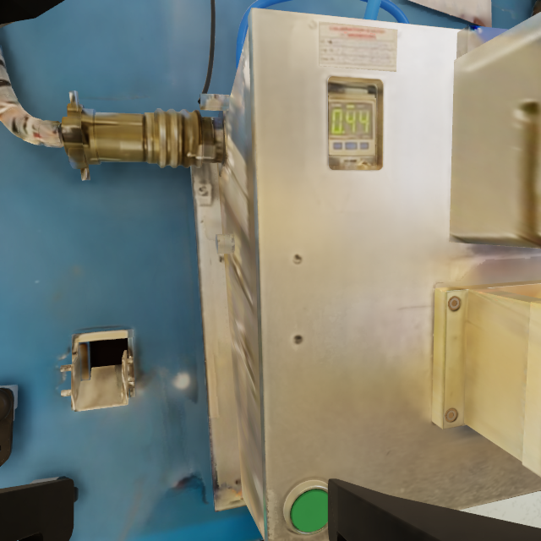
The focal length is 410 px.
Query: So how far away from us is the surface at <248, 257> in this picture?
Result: About 235 millimetres.
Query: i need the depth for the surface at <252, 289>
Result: About 229 millimetres.
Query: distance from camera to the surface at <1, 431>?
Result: About 277 millimetres.
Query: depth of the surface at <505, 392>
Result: About 204 millimetres.
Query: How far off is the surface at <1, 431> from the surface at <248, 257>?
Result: About 210 millimetres.
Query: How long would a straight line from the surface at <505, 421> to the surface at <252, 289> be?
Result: About 146 millimetres.
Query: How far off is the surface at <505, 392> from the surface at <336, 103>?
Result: About 169 millimetres.
